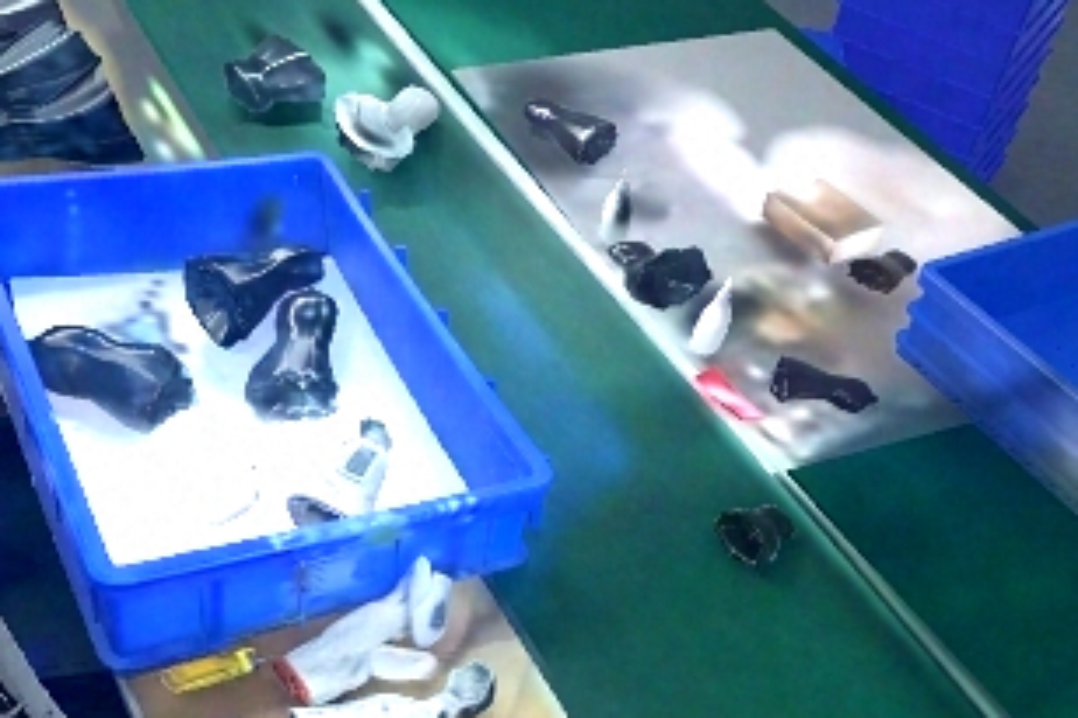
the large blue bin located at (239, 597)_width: 43 cm
